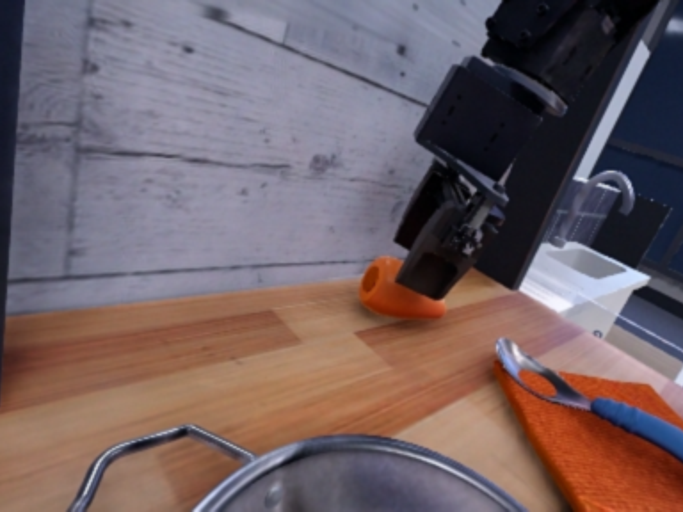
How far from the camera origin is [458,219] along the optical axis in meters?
0.18

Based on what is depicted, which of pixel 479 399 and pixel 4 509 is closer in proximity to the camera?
pixel 4 509

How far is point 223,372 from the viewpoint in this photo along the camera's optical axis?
0.17 m

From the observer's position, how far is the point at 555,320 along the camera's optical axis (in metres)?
0.31

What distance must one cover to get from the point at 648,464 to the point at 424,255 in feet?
0.44

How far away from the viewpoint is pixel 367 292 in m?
0.23

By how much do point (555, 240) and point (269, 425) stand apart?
53.4 centimetres

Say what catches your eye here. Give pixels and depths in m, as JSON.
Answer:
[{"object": "spoon", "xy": [625, 416], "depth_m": 0.173}]

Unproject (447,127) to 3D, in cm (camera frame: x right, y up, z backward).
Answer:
(4.9, 5.9, -18.7)

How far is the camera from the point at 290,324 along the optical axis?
20.8 cm

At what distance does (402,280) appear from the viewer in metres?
0.20

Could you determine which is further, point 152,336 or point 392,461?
point 152,336

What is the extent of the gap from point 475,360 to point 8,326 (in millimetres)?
203

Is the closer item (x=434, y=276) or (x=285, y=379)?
(x=285, y=379)

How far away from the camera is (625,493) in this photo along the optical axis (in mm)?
146

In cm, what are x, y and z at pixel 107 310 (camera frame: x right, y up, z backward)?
(-9.4, -2.2, -18.3)

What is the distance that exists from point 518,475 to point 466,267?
3.37 inches

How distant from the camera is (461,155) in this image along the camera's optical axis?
0.19 m
